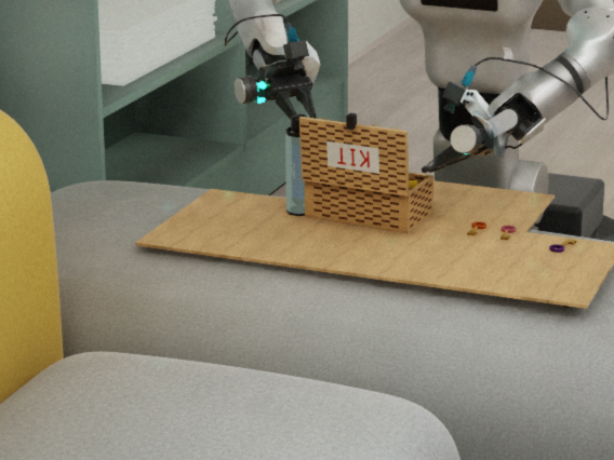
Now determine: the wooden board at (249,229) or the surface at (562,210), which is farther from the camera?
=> The surface at (562,210) is the more distant one.
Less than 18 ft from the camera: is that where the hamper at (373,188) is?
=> yes
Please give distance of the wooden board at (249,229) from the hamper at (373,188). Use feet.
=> approx 0.6 ft
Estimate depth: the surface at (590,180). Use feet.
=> 10.7 ft.
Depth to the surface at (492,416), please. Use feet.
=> That's 7.3 ft.
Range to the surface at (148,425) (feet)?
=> It's roughly 6.6 ft from the lens.
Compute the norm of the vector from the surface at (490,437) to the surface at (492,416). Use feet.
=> ~0.1 ft
